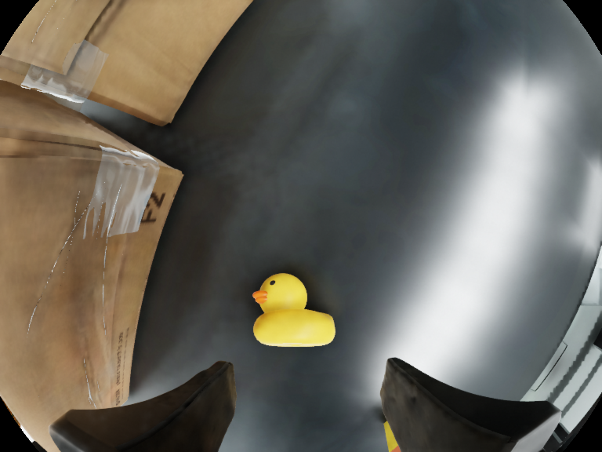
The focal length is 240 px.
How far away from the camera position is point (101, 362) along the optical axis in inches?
4.81

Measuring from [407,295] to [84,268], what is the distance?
193 millimetres

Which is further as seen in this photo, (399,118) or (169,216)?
(169,216)

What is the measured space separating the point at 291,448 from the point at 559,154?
1.200ft

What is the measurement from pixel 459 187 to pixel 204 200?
0.171m

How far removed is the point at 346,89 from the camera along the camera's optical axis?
0.445 feet

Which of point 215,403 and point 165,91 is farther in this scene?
point 165,91

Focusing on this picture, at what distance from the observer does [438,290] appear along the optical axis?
13.6cm

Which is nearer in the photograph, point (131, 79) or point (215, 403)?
point (215, 403)

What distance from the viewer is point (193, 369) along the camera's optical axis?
16.9cm

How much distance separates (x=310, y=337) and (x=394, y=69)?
0.174m

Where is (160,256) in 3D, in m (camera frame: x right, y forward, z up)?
(-0.111, 0.164, -0.024)

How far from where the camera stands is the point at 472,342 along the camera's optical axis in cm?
13.3

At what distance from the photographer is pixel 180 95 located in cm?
14.2

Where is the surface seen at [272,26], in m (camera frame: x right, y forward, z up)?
(-0.022, 0.139, 0.155)

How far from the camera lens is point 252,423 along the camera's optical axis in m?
0.165

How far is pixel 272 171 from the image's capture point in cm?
14.6
